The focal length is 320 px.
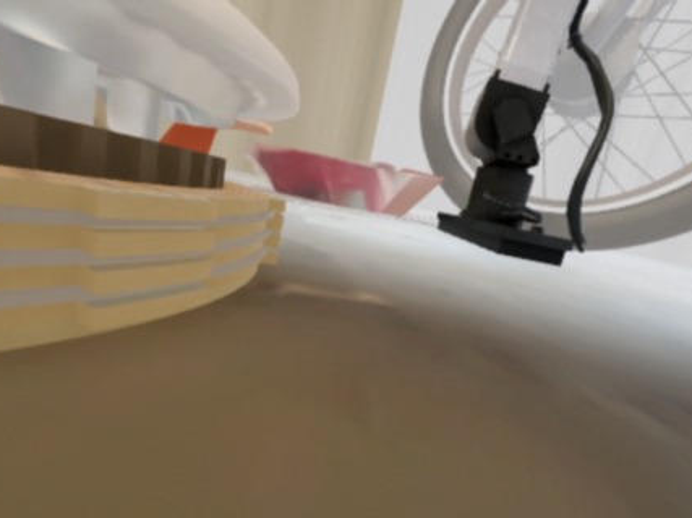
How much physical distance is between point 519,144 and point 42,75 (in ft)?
1.129

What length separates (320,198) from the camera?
50.1cm

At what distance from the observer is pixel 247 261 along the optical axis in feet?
0.221

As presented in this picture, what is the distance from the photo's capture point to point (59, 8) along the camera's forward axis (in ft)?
0.135

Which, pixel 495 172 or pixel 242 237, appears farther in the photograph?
pixel 495 172

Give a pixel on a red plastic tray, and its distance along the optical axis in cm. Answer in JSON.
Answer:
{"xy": [333, 180], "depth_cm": 47.7}

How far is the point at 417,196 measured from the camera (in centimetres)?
57.8

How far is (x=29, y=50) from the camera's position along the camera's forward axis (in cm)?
5.1

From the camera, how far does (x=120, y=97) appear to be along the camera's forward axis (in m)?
0.086

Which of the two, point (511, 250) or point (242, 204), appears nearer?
point (242, 204)

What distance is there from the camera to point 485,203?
332 mm

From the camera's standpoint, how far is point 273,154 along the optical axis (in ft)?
1.552

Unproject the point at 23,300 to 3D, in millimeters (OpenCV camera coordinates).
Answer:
(-35, 4, 37)

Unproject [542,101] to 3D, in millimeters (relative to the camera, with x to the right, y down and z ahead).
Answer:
(197, -158, 301)

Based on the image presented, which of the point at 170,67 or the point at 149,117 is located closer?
the point at 170,67

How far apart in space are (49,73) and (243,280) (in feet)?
0.151

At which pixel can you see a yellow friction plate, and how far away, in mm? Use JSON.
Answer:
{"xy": [200, 238], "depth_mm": 49}

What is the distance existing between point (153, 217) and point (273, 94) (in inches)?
1.73
